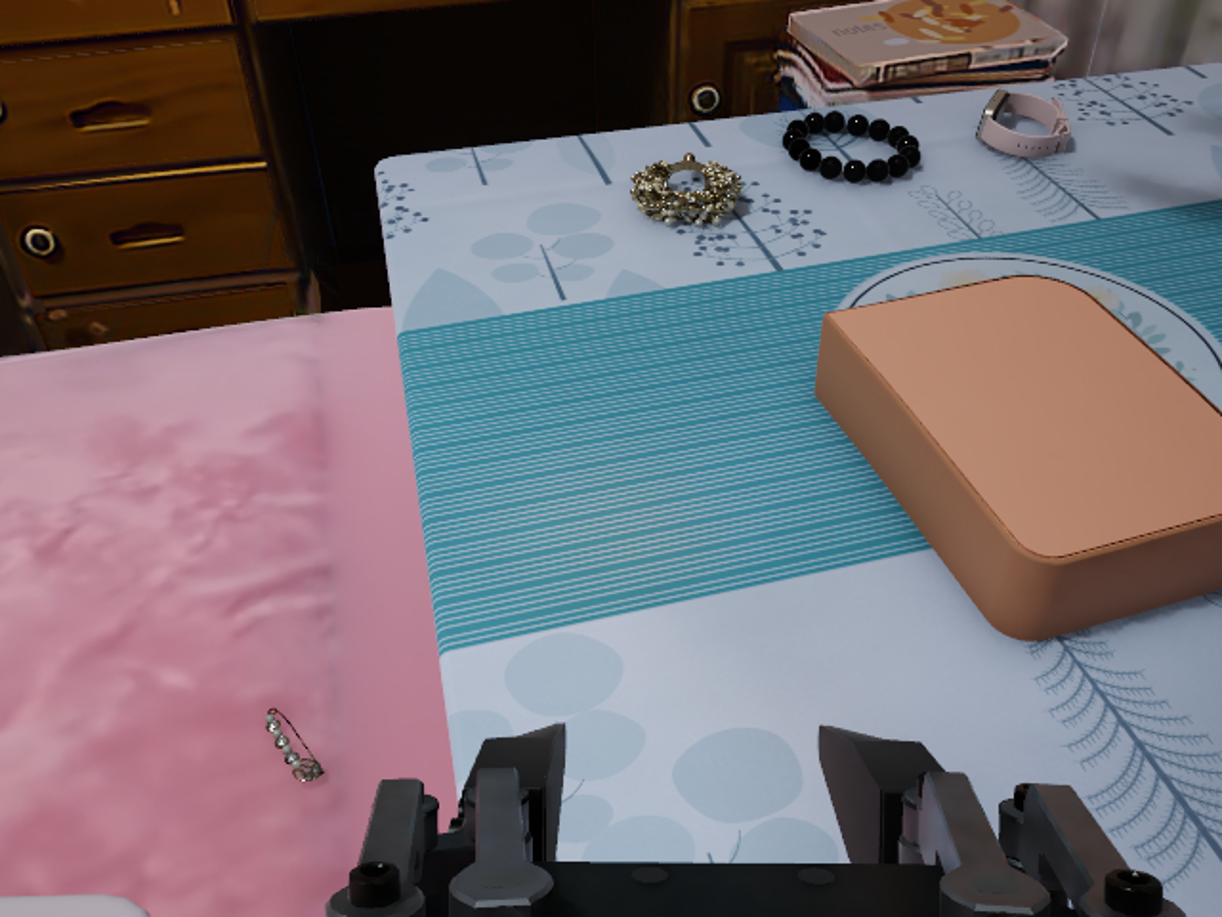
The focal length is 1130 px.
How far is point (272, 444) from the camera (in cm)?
75.5
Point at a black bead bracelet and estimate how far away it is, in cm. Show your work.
Location: (797, 134)
Opposite edges: (782, 137), (920, 158)
Size in pixels = √((920 - 782)² + (158 - 137)²) = 140 px
Real size ≈ 9.4 cm
Depth = focal length × real size / size in pixels = 1130 × 9.4 / 140 = 75.9 cm
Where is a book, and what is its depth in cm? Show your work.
Location: (852, 29)
Opposite edges: (811, 52), (1042, 19)
Size in pixels = √((1042 - 811)² + (52 - 19)²) = 233 px
Real size ≈ 25.8 cm
Depth = focal length × real size / size in pixels = 1130 × 25.8 / 233 = 125.1 cm
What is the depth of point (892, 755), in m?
0.188
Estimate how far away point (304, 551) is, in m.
0.685
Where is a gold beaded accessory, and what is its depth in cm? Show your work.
Location: (720, 203)
Opposite edges: (630, 190), (740, 190)
Size in pixels = 740 - 630 = 110 px
Real size ≈ 6.9 cm
Depth = focal length × real size / size in pixels = 1130 × 6.9 / 110 = 70.9 cm
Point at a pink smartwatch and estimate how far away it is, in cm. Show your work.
Location: (1033, 109)
Opposite edges: (981, 117), (1070, 132)
Size in pixels = √((1070 - 981)² + (132 - 117)²) = 90 px
Real size ≈ 6.0 cm
Depth = focal length × real size / size in pixels = 1130 × 6.0 / 90 = 75.3 cm
